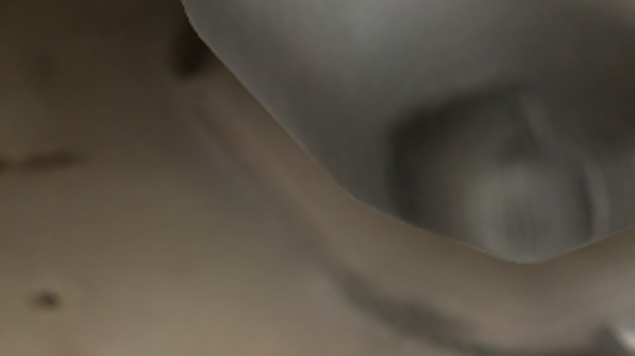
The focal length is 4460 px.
The camera sees the grey metal cover @ (484, 124) at a depth of 55.6 cm.
The spot at (420, 190) is at a depth of 56.3 cm.
The spot at (488, 172) appears at a camera distance of 55.7 cm.
In camera coordinates, the spot at (484, 150) has a depth of 55.6 cm.
The z-distance from the camera to the spot at (280, 113) is 57.7 cm.
Between the spot at (488, 172) and the grey metal cover @ (484, 124), the distance is 0.6 cm.
